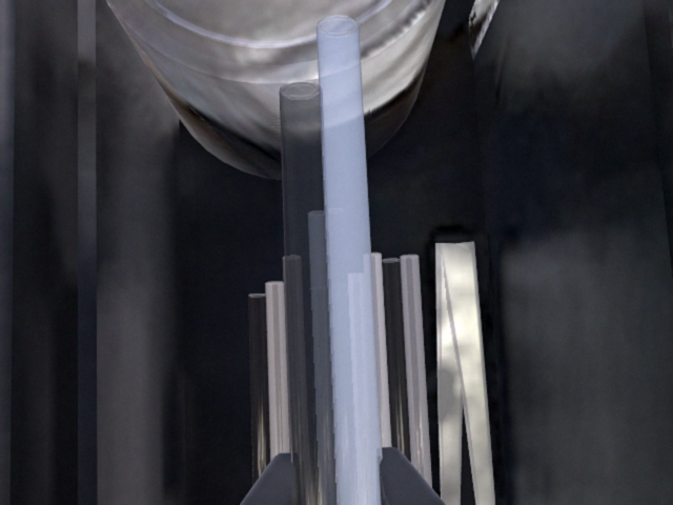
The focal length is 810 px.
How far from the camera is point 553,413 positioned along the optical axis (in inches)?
7.81

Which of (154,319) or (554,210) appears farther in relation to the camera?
(154,319)

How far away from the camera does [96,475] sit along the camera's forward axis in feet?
0.550

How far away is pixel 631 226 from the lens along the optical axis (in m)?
0.141

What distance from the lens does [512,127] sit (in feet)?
0.747

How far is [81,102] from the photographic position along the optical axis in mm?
179

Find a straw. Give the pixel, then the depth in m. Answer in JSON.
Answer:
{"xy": [346, 135], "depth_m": 0.112}

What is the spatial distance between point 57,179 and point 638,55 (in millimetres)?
141

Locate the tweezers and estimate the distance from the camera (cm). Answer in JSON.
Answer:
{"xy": [463, 291], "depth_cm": 26.4}

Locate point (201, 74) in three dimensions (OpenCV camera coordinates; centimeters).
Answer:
(-3.1, -4.1, 18.6)

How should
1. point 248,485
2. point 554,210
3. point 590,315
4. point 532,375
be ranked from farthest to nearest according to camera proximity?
1. point 248,485
2. point 532,375
3. point 554,210
4. point 590,315

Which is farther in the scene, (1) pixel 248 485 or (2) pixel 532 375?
(1) pixel 248 485

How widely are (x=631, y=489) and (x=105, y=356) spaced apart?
11.1 cm

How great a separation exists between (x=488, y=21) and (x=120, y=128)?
121 millimetres

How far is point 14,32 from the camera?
0.182 metres

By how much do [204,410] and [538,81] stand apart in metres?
0.148

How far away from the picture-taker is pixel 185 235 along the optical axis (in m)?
0.274

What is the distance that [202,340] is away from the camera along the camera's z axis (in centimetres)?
26.9

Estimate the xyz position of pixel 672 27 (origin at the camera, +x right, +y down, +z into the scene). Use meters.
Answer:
(0.084, -0.056, 0.202)
